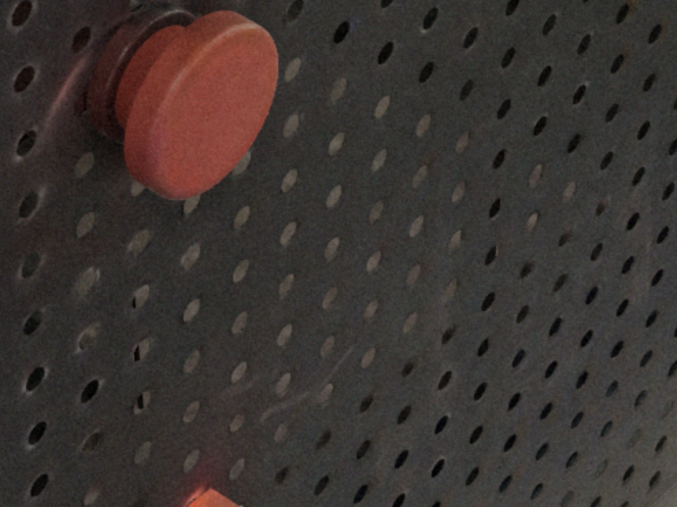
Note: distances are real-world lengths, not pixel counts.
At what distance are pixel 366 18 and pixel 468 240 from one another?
0.107 meters

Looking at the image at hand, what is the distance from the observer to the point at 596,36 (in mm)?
812

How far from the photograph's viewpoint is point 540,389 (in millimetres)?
886

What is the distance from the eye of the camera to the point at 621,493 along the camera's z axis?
972 millimetres

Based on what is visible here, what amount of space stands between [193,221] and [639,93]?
0.613 ft

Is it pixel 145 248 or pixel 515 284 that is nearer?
pixel 145 248

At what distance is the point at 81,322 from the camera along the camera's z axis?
681mm

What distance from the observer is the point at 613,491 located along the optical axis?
38.01 inches

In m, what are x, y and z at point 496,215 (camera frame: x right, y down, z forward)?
(0.039, -0.009, 0.814)

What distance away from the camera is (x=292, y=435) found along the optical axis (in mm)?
782

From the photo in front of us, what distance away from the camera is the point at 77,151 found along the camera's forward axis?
2.127 feet

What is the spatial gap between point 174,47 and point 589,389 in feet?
1.022

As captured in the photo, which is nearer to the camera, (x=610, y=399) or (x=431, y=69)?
(x=610, y=399)

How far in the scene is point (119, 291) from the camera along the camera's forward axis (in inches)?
27.04

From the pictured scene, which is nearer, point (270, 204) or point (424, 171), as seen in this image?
point (270, 204)

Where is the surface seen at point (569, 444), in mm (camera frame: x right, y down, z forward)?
(64, 53, 921)

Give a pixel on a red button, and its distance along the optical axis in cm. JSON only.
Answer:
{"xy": [203, 71], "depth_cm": 63.0}

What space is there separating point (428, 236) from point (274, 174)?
0.272 feet
